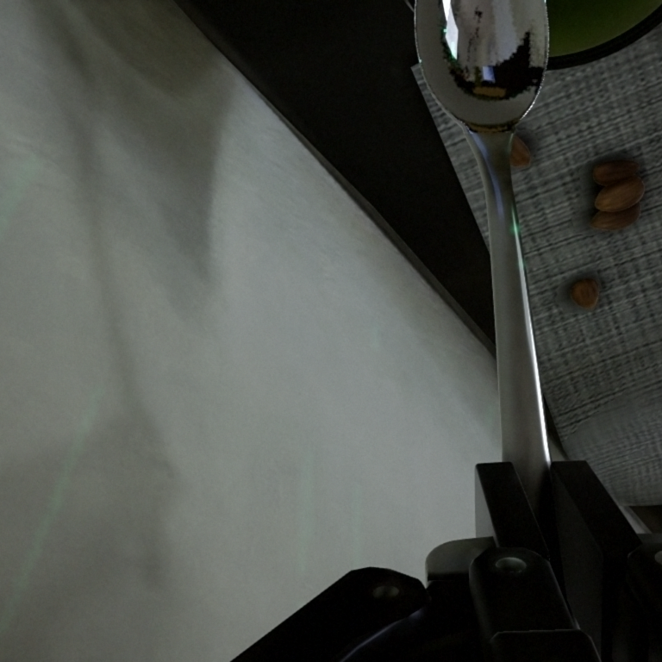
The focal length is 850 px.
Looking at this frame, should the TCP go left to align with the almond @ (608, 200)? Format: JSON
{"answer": false}
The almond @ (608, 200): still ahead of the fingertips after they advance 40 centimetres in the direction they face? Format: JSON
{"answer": false}
